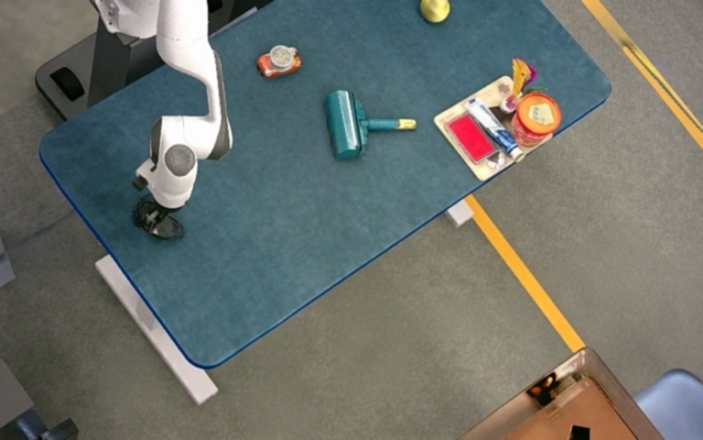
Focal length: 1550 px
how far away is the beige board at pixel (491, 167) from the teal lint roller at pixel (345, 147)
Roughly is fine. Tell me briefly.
That's roughly 0.4 metres.
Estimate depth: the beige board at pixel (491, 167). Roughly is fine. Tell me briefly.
Roughly 4.0 metres.
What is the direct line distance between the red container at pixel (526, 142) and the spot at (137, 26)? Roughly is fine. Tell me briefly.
It comes to 1.0 metres.
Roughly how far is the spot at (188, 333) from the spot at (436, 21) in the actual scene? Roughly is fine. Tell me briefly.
Close to 1.1 metres.
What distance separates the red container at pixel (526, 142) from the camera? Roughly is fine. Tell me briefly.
4.0 metres or so.
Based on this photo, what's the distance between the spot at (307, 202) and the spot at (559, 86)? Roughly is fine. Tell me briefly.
Approximately 0.8 metres.
